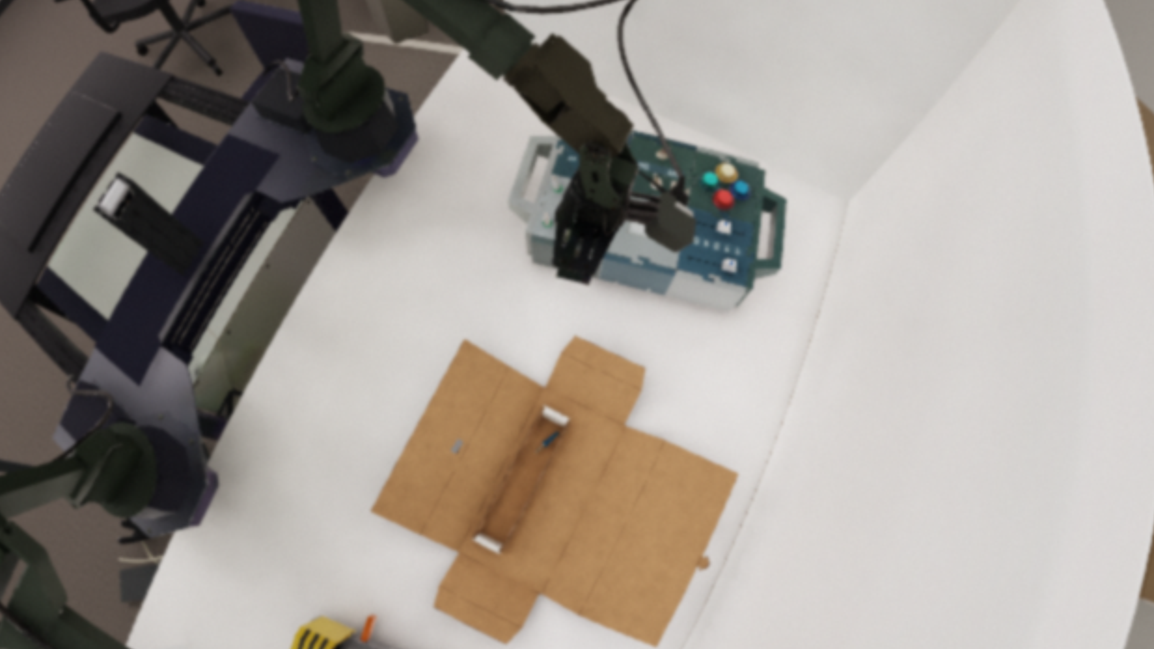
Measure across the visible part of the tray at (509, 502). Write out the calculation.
True size ≈ 19.8 cm
Edge pixels: (486, 546), (558, 412)
Size in pixels = sqrt((558 - 486)^2 + (546 - 412)^2) = 152 px
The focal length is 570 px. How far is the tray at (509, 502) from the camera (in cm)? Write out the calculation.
Depth = focal length * true size / size in pixels = 570 * 19.8 / 152 = 74.2 cm
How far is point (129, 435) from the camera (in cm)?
58.1
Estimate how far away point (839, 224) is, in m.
0.85
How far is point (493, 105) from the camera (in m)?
0.95
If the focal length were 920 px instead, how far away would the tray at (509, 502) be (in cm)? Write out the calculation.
Depth = focal length * true size / size in pixels = 920 * 19.8 / 152 = 119.8 cm
